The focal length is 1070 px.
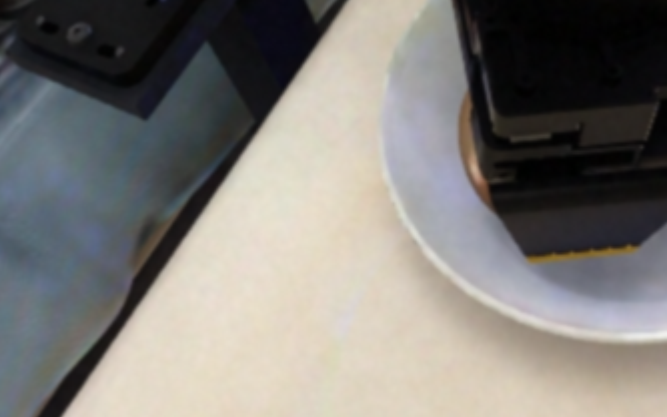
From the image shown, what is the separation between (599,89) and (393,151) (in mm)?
115

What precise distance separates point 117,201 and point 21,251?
0.077m

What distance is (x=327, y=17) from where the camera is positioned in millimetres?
1064

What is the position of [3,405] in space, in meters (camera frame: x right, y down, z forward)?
(-0.198, 0.118, 0.679)

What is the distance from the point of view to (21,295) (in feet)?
2.182

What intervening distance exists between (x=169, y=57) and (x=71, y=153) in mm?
214

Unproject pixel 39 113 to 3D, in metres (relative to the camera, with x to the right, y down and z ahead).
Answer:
(-0.172, -0.057, 0.651)

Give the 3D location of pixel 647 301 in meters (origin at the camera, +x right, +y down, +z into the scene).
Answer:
(0.108, 0.032, 0.360)

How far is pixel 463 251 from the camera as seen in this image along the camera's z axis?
358 millimetres

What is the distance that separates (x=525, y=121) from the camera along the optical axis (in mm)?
262

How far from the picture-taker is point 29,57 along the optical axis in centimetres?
50.5

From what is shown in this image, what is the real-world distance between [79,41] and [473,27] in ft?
0.832

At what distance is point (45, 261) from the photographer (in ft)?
2.213

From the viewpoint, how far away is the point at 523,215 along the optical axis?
29.3 centimetres

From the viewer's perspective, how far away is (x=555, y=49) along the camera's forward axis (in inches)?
10.81

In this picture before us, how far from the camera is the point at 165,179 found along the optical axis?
739mm
